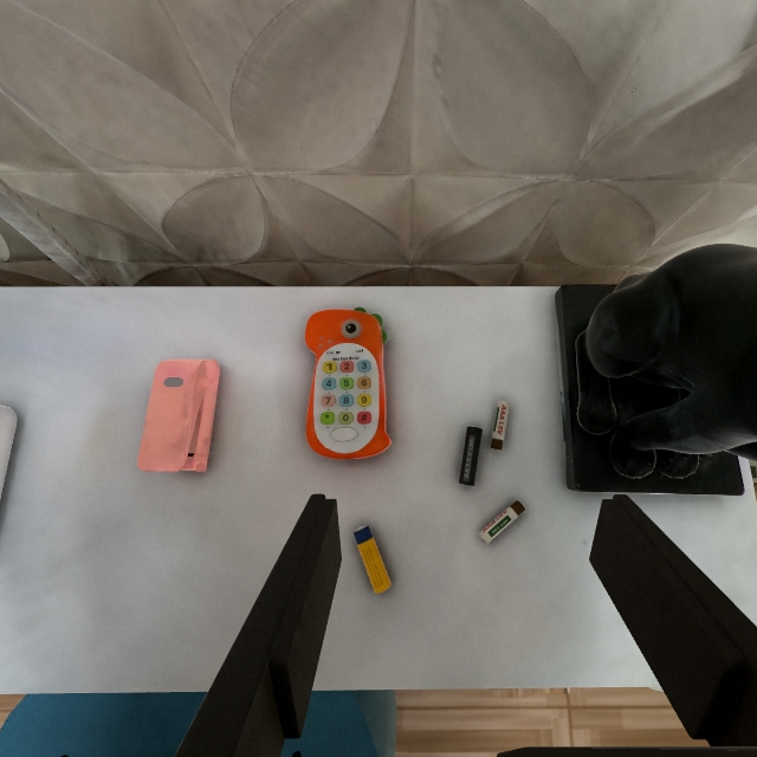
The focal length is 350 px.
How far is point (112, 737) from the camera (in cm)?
47.1
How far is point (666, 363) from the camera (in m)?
0.22
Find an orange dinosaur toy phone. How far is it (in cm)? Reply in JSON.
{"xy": [343, 337], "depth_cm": 30.9}
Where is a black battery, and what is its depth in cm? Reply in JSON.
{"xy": [467, 479], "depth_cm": 29.1}
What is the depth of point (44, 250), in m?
0.33
